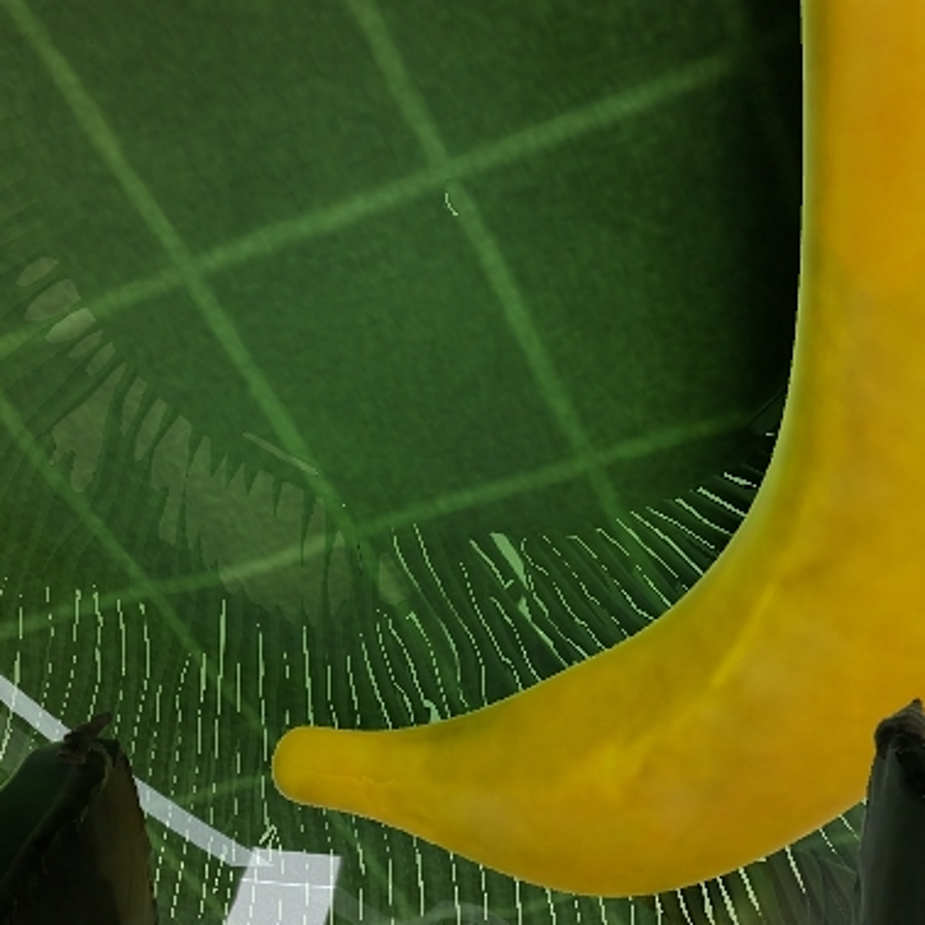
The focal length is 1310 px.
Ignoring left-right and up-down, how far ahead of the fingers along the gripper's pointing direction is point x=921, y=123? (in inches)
1.4 in
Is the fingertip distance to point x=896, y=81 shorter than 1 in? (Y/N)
N
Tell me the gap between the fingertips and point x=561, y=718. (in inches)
3.2 in
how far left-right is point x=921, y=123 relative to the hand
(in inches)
1.4 in right
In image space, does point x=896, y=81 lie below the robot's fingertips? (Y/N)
N
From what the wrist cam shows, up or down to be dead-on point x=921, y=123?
up
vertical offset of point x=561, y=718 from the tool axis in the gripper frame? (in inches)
1.6 in down
